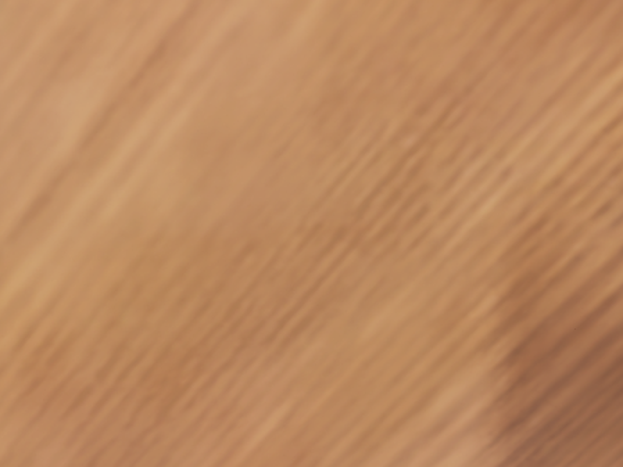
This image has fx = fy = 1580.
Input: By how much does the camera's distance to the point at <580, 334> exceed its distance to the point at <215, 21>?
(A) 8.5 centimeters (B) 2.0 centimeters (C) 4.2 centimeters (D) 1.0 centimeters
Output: (B)
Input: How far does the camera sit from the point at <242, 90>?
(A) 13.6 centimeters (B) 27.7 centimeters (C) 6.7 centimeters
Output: (A)
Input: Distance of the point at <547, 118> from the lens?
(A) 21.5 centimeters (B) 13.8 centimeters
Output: (B)
